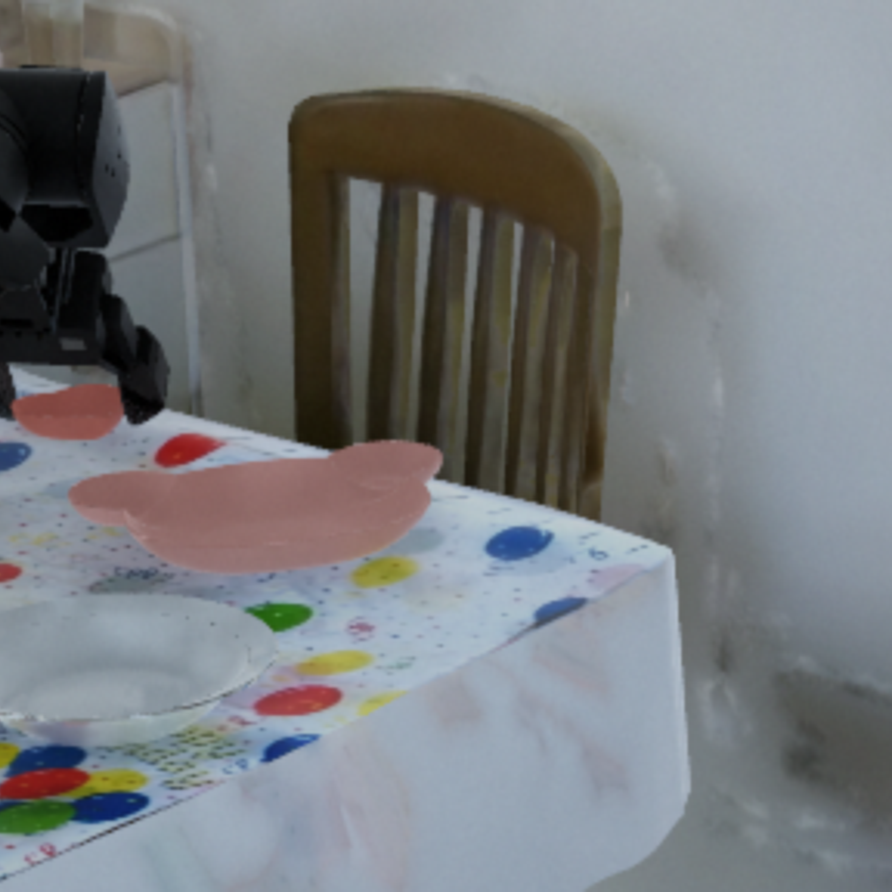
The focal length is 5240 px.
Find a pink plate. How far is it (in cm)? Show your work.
Pixel: (376, 512)
Endpoints: (130, 529), (430, 495)
Size in the image = sqrt((430 - 130)^2 + (529 - 495)^2) = 302 px
Real size: about 18.5 cm
Depth = focal length * real size / size in the image = 5240 * 18.5 / 302 = 321.0 cm
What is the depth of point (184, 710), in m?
2.879
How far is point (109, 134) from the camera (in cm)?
294.4
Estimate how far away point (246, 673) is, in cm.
293.6
